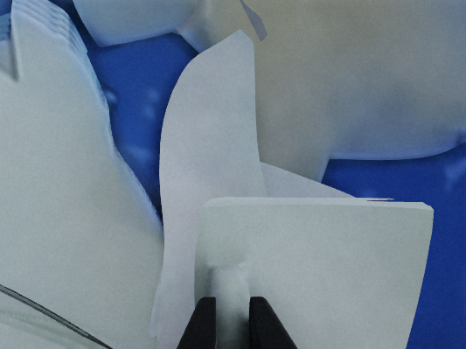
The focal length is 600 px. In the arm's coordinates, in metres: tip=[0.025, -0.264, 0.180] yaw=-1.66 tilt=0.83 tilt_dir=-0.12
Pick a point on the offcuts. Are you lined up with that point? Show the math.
Offcuts: at (256, 24)
Spot straight below the gripper: (206, 326)
Gap right in the picture ≈ 0.031 m
Gap up in the picture ≈ 0.185 m
Picture right, in the arm's axes = (cos(yaw), sin(yaw)) = (cos(-1.66), sin(-1.66)) = (-0.089, -0.996)
Picture up, in the arm's axes = (-sin(yaw), cos(yaw)) = (0.996, -0.089)
Move = gap right × picture right + gap up × picture up = 0.031 × (-0.089, -0.996) + 0.185 × (0.996, -0.089) = (0.182, -0.047) m
New position = tip + move = (0.025, -0.264) + (0.182, -0.047) = (0.207, -0.311) m
Length of the move = √(0.182² + (-0.047)²) = 0.188 m
Lined up (within 0.02 m)? 0.188 ≥ 0.02, so no
